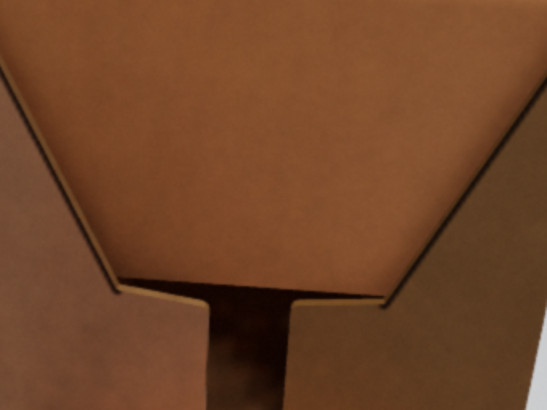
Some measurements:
**I want to know how far pixel (501, 391) is from the camera.**
Approximately 12.6 cm.

**Is pixel (538, 391) more remote from the camera than pixel (287, 250)?**
yes

**If you stretched a string from pixel (538, 391) straight to pixel (501, 391), how long would it be?**
Estimated: 23.2 cm.

**pixel (256, 332) further than 10 cm from cam**
yes

